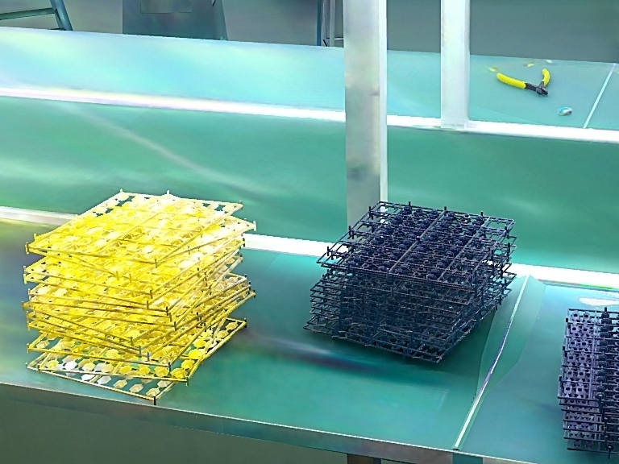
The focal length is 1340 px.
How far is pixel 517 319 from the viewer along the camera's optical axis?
5.059ft

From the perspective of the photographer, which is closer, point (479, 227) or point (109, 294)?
point (109, 294)

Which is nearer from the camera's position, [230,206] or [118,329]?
[118,329]

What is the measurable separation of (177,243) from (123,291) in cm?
7.9

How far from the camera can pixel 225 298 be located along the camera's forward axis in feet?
4.987

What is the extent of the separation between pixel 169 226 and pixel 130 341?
18.8 cm

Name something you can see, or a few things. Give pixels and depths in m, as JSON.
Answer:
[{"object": "dark plastic runner", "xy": [600, 373], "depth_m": 1.315}, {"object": "yellow runner", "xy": [140, 226], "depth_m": 1.539}]

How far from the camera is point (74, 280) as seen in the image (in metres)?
1.465

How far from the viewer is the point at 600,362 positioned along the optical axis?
1.331 meters

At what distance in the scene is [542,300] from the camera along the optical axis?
1.600 meters

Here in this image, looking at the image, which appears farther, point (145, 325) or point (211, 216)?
point (211, 216)

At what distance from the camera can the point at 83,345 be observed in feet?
4.935

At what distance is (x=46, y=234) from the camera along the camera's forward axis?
153.0 cm

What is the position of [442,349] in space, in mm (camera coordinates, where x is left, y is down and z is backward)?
(-148, 130, -1485)

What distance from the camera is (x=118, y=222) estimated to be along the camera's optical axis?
1553mm

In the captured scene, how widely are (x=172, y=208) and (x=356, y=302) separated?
10.09 inches

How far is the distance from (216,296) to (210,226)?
79 mm

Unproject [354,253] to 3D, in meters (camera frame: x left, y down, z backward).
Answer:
(-0.051, 0.024, -1.512)
